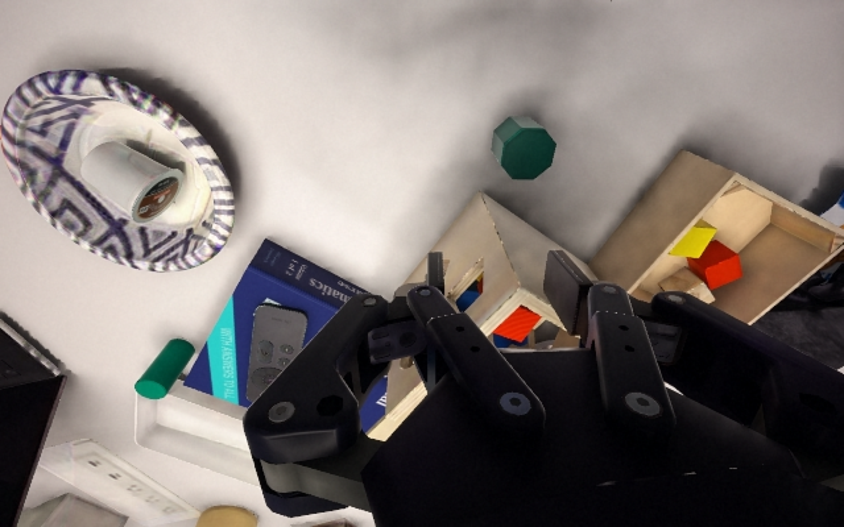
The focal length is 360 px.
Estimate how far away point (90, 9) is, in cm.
23.8
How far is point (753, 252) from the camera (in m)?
0.338
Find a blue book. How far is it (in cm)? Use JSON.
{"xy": [219, 377], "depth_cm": 36.6}
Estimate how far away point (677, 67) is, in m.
0.265
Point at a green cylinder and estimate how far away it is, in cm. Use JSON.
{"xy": [177, 357], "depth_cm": 38.0}
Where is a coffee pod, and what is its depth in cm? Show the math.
Pixel: (135, 175)
Opposite edges: (118, 204), (141, 154)
Size in the image = √((141 - 118)² + (204 - 154)²) = 55 px
Real size ≈ 4.1 cm
Distance = focal length × real size / size in the image = 360 × 4.1 / 55 = 26.8 cm
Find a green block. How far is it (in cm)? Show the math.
Pixel: (525, 161)
Opposite edges: (502, 121), (543, 172)
Size in the image = √((543 - 502)² + (172 - 121)²) = 65 px
Real size ≈ 5.1 cm
Distance = focal length × real size / size in the image = 360 × 5.1 / 65 = 28.2 cm
